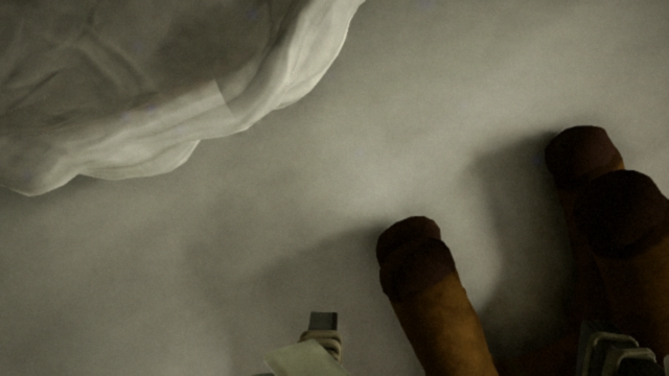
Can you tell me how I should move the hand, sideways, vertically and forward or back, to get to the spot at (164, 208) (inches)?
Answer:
left: 4.0, up: 0.5 and forward: 4.0
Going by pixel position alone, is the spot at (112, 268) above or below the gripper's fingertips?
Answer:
above
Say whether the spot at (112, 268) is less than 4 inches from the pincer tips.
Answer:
no
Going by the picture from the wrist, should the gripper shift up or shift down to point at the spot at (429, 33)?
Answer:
up
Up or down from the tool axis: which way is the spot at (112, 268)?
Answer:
down
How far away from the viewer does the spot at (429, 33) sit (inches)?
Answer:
10.0
